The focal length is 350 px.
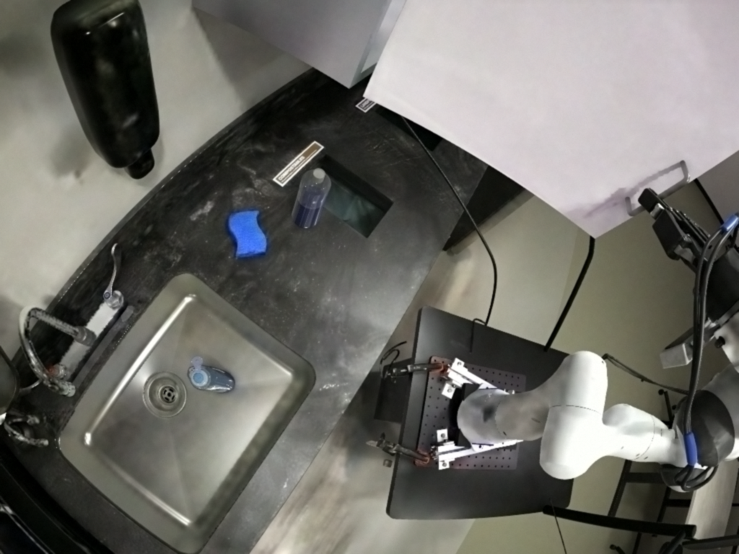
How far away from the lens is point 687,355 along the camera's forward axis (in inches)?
9.97

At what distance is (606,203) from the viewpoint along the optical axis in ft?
1.29

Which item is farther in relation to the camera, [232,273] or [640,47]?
[232,273]

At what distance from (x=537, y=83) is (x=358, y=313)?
60.7 centimetres

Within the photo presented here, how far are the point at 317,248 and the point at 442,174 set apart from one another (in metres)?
0.42

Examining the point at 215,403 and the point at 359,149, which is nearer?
the point at 215,403

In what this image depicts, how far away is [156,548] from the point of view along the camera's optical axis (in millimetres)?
474

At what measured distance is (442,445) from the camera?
2.663 feet

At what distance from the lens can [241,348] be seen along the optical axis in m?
0.82

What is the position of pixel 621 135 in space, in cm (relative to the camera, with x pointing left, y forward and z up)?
(-28.4, 30.3, 16.0)

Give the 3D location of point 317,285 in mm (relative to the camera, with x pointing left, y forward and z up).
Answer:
(117, 788, -19)

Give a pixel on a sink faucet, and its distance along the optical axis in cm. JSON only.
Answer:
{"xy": [42, 374], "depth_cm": 31.7}

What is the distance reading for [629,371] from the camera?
602 millimetres

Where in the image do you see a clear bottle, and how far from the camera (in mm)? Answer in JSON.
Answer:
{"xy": [315, 198], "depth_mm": 702}

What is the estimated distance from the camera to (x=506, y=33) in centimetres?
26.6

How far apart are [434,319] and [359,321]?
0.29 meters

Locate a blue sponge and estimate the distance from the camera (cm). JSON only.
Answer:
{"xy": [255, 244], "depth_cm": 75.1}

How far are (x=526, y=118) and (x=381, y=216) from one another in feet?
2.39

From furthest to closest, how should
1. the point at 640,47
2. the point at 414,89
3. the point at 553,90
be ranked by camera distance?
the point at 414,89 > the point at 553,90 > the point at 640,47

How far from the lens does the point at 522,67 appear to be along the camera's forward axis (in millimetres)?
292
